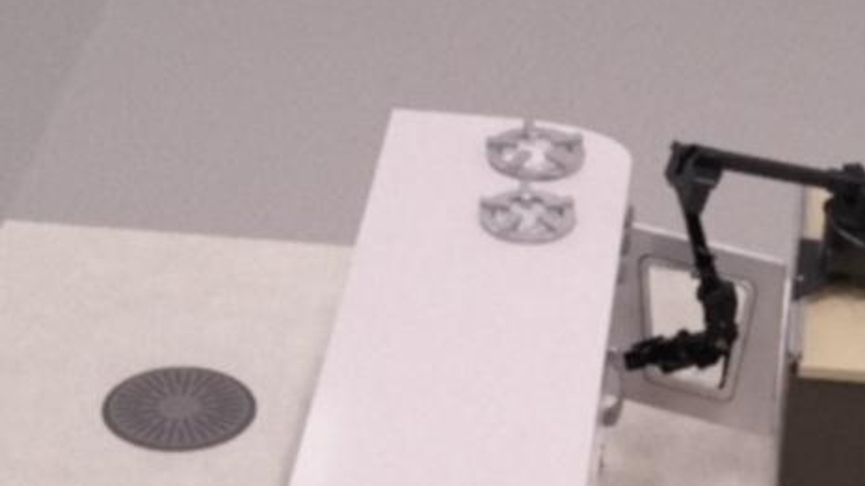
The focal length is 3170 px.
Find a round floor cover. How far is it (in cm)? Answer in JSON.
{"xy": [162, 414], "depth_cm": 471.0}
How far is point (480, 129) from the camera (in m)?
4.46
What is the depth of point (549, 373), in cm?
395.0
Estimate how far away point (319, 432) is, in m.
3.82
